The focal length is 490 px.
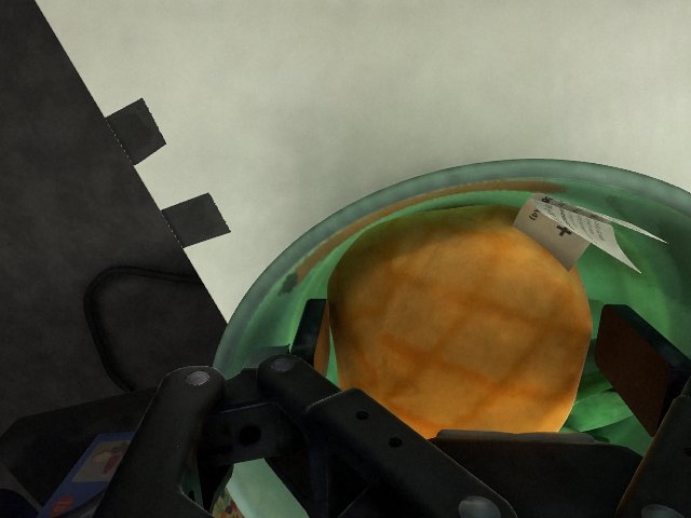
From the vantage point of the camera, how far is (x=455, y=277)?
127 millimetres

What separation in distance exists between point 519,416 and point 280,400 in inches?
2.66

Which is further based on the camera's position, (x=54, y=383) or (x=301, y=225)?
(x=54, y=383)

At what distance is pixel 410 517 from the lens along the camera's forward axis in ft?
0.242

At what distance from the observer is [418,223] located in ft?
0.462

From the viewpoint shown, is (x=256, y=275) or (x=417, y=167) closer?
(x=417, y=167)

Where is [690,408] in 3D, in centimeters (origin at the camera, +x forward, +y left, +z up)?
(9.1, -6.4, -2.8)

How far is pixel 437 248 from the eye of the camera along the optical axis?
132 mm

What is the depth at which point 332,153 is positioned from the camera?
0.196 m

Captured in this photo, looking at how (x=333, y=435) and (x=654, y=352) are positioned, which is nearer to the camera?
(x=333, y=435)

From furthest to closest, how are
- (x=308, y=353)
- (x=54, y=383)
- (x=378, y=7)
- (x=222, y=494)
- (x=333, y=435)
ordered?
(x=54, y=383) > (x=222, y=494) > (x=378, y=7) > (x=308, y=353) > (x=333, y=435)

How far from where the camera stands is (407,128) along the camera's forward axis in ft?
0.626

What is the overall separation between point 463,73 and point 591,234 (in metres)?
0.103

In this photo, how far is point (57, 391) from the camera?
4.163 ft

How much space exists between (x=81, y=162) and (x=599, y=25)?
105.3 centimetres

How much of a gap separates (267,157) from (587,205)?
0.393 feet

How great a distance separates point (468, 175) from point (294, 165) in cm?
10.5

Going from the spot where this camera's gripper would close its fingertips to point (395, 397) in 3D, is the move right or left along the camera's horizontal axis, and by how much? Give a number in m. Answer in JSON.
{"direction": "left", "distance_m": 0.024}

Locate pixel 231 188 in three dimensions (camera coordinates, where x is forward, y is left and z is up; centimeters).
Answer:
(20.5, 4.8, 3.0)

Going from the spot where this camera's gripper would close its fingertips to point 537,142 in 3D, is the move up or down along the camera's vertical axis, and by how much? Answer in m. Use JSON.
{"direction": "up", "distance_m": 0.063}

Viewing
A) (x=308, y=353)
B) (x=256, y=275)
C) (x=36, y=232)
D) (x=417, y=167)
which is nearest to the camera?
(x=308, y=353)

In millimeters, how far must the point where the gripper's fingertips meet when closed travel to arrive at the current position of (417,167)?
61

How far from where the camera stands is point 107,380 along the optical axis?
1.244 meters

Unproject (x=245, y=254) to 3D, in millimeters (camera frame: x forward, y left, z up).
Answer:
(217, 44, 2)

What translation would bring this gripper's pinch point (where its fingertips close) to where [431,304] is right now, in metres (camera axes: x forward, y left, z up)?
(-0.042, 0.016, 0.006)

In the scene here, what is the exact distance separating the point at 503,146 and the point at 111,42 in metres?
0.154

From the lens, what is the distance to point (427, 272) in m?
0.130
